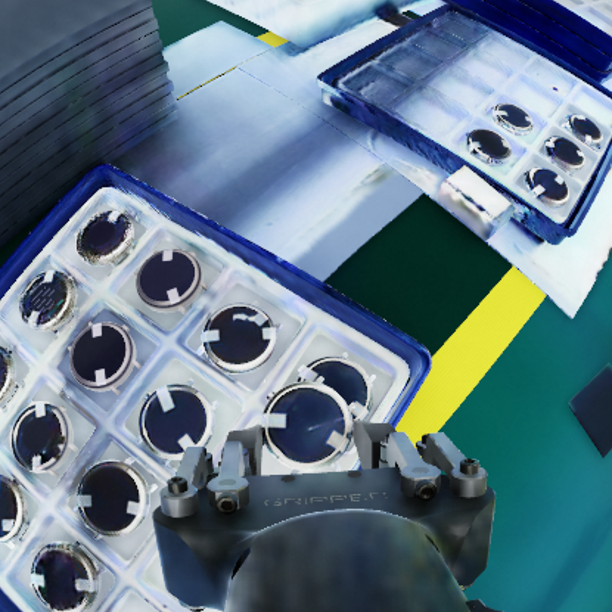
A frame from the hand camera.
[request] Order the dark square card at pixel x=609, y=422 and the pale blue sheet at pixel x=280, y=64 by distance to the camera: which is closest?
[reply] The dark square card
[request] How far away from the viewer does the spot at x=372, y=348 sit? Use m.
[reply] 0.271 metres
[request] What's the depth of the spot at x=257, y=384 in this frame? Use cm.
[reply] 27.1 centimetres
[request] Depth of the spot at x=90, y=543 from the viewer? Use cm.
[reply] 21.6 centimetres
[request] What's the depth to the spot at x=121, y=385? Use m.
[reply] 0.268 metres
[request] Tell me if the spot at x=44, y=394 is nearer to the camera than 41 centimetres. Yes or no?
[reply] Yes
